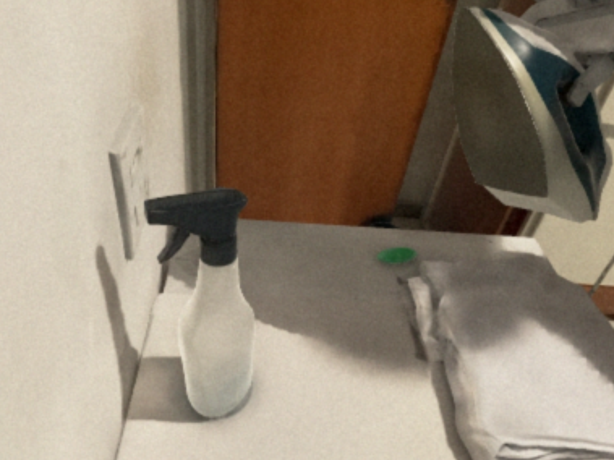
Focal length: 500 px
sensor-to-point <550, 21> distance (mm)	554
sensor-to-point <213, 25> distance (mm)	1349
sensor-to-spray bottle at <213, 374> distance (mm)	444
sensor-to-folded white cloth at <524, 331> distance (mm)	581
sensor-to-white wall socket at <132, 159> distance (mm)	409
